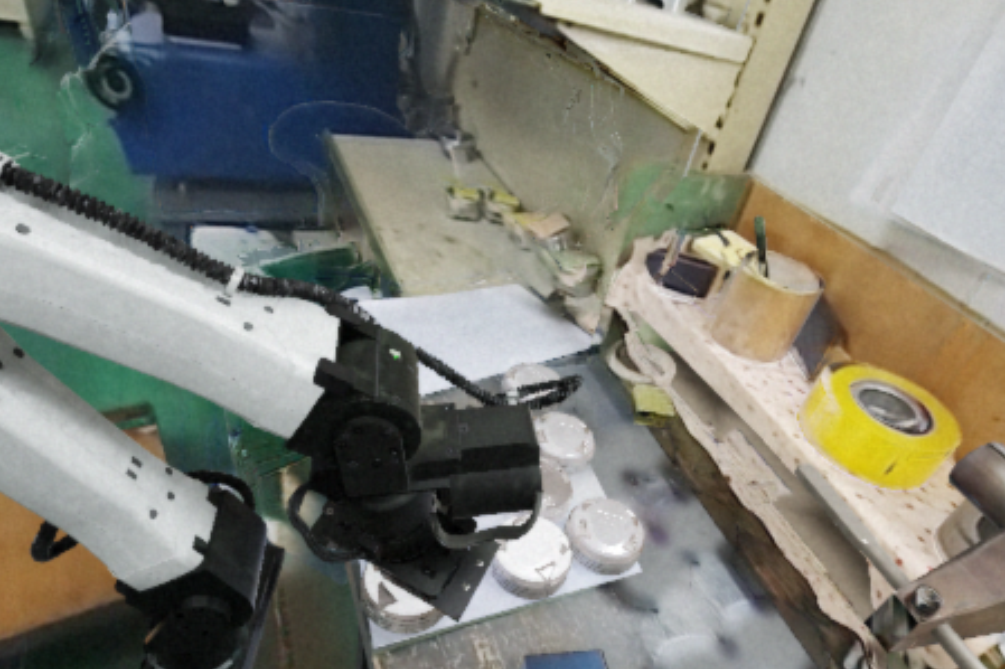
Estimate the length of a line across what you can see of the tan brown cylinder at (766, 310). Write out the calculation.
Physical size ≈ 13.4 cm
Endpoints: (746, 362), (789, 255)
Size in pixels = √((789 − 746)² + (362 − 255)²) = 115 px
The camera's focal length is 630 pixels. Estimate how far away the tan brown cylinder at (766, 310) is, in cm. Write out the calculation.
Depth = focal length × physical size / size in pixels = 630 × 13.4 / 115 = 73.4 cm
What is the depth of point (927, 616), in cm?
19.6
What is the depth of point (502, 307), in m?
1.036
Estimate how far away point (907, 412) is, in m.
0.616
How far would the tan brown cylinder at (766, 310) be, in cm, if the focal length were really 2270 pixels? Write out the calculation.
Depth = focal length × physical size / size in pixels = 2270 × 13.4 / 115 = 264.5 cm
